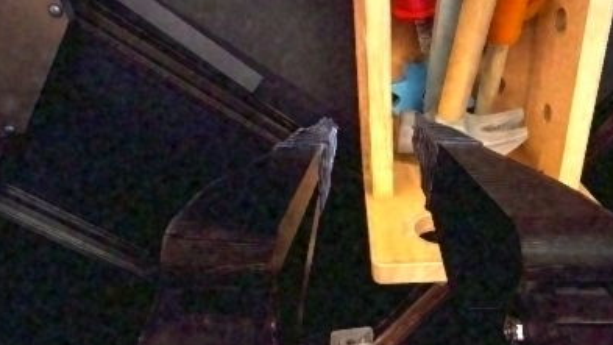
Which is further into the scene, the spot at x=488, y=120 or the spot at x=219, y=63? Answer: the spot at x=219, y=63
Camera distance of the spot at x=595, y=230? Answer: 73 mm
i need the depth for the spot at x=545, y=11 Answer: 255 mm
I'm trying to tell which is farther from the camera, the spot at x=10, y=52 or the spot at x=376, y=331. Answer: the spot at x=376, y=331
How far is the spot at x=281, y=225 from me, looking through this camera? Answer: 83 mm
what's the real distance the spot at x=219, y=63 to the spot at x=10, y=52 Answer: 121 mm
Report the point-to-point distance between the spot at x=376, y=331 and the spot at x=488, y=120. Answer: 237 mm
